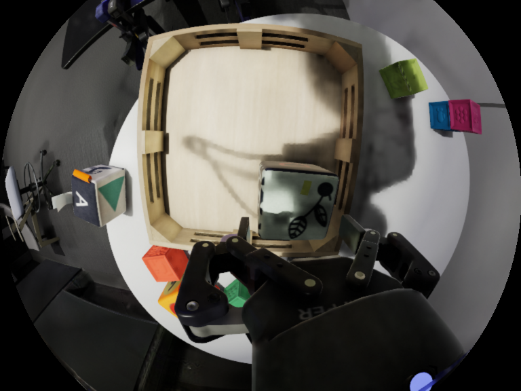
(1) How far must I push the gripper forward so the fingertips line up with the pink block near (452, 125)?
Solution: The pink block near (452, 125) is 3.9 centimeters ahead.
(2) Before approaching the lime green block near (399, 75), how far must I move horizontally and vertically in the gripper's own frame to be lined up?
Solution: In gripper coordinates, pointing the fingers straight at the lime green block near (399, 75) calls for a shift of 17.5 centimeters to the right and 19.4 centimeters up.
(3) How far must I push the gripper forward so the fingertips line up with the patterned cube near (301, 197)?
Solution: The patterned cube near (301, 197) is 1.2 centimeters ahead.
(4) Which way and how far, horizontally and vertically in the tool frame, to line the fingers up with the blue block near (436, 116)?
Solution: Aligning the claw with the blue block near (436, 116) in the gripper's frame takes 30.9 centimeters to the right and 15.8 centimeters up.
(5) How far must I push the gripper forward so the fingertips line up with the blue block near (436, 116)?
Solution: The blue block near (436, 116) is 8.0 centimeters ahead.
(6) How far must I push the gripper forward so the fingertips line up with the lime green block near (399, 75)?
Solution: The lime green block near (399, 75) is 5.7 centimeters ahead.
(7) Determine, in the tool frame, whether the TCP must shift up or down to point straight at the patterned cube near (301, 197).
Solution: For pointing at the patterned cube near (301, 197), the required vertical shift in the end effector's frame is up.
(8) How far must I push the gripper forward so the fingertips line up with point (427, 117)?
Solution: Point (427, 117) is 9.7 centimeters ahead.
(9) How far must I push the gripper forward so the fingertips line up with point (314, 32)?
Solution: Point (314, 32) is 4.3 centimeters ahead.
